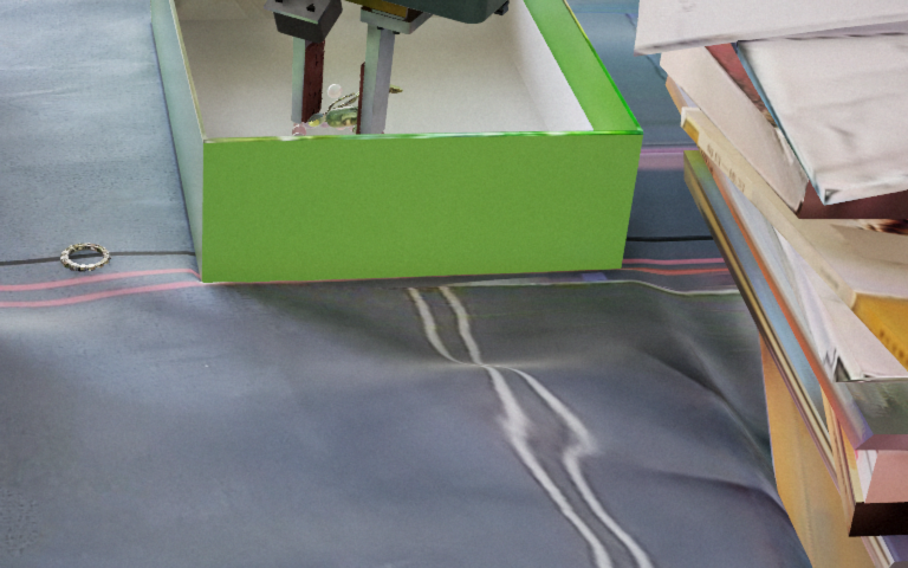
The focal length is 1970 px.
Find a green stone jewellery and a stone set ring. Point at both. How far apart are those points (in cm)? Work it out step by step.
Green stone jewellery: pixel (341, 115), depth: about 94.8 cm
Stone set ring: pixel (108, 257), depth: about 91.0 cm
Difference in the image plane: about 12.6 cm
Depth difference = 94.8 - 91.0 = 3.8 cm
Total distance = sqrt(difference in the image plane^2 + depth difference^2) = sqrt(12.6^2 + 3.8^2) = 13.2 cm
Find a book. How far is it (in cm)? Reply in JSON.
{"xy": [864, 279], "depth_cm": 73.5}
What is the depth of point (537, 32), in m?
1.073
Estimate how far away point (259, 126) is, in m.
1.031
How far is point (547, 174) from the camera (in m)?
0.911
